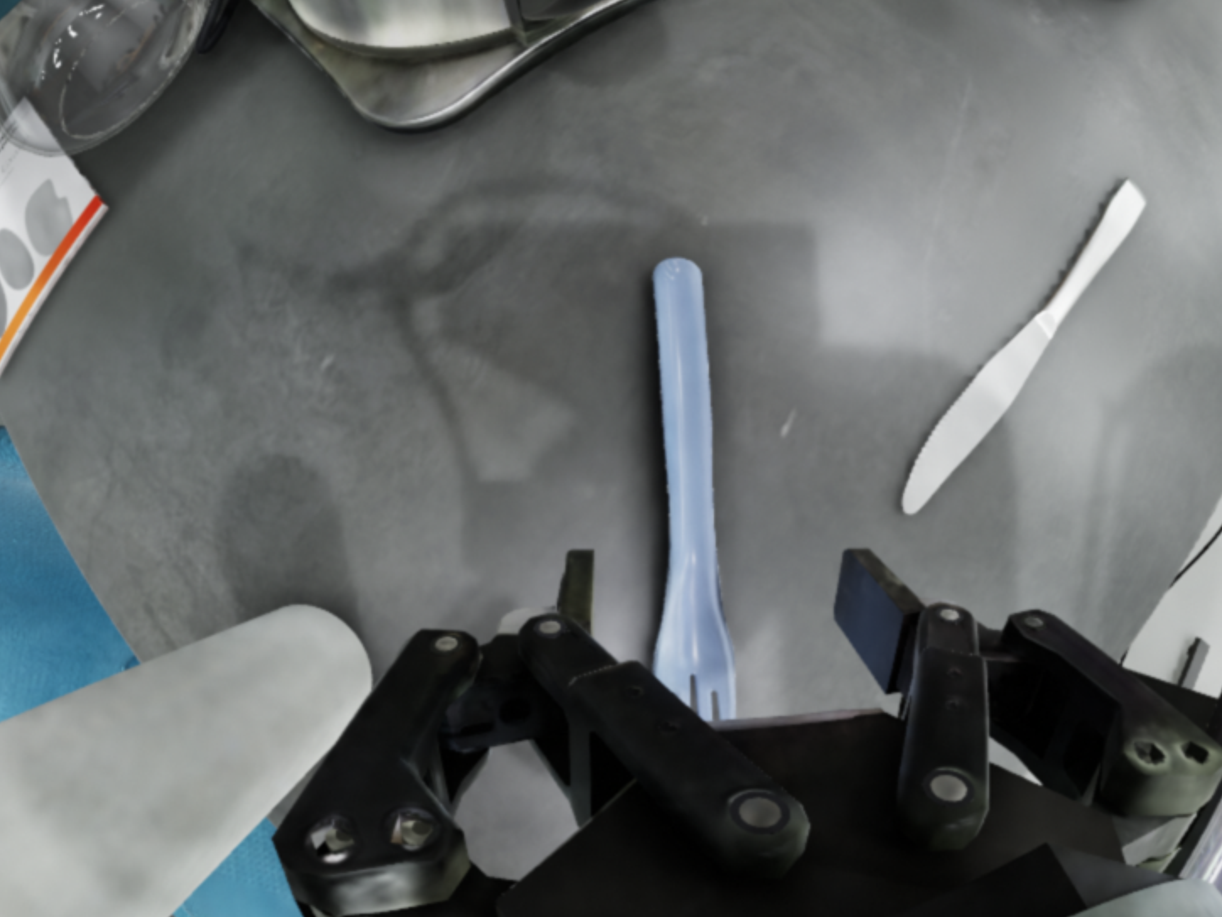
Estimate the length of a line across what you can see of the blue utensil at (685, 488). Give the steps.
Physical size: about 14.5 cm
Opposite edges: (676, 258), (694, 676)
Apparent size = sqrt((694 - 676)^2 + (676 - 258)^2) = 418 px
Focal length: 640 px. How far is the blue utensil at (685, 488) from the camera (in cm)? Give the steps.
Depth = focal length * physical size / apparent size = 640 * 14.5 / 418 = 22.2 cm
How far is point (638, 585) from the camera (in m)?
0.21
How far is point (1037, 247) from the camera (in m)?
0.22
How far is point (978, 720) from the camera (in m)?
0.08
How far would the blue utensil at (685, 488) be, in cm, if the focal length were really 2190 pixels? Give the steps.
Depth = focal length * physical size / apparent size = 2190 * 14.5 / 418 = 76.0 cm
